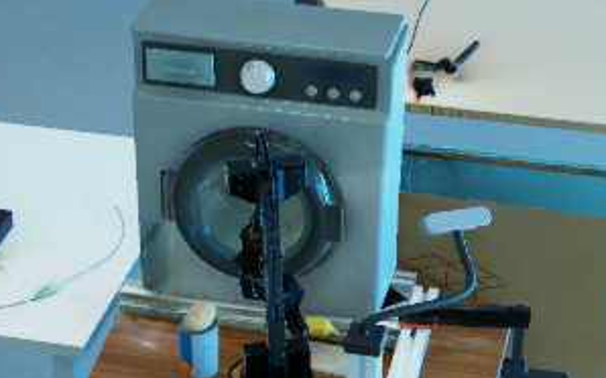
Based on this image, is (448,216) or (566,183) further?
(566,183)

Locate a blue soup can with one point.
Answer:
[200,354]

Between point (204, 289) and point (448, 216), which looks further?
point (204, 289)

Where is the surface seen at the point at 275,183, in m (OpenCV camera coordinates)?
(-0.036, -0.007, 2.232)

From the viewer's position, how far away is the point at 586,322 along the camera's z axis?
2790mm

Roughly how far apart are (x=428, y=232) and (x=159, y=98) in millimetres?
539

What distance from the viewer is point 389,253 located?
8.793ft

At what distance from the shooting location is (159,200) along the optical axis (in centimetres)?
263.1

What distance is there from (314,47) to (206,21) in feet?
0.58

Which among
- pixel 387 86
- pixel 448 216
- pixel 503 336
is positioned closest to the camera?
pixel 448 216

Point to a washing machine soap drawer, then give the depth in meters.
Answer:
[157, 59], 2.526 meters

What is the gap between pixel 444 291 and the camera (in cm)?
282.5

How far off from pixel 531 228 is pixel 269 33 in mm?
552

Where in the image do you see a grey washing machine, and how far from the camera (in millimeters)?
(362,104), 2489 millimeters

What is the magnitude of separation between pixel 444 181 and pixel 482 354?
33.3 centimetres

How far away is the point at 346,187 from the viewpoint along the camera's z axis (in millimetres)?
2545

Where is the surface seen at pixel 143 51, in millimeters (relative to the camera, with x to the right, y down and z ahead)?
(-233, -200, 2530)

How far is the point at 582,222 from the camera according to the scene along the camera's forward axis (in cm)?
270.3

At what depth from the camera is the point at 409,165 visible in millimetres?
2838

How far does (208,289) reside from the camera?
2691 mm
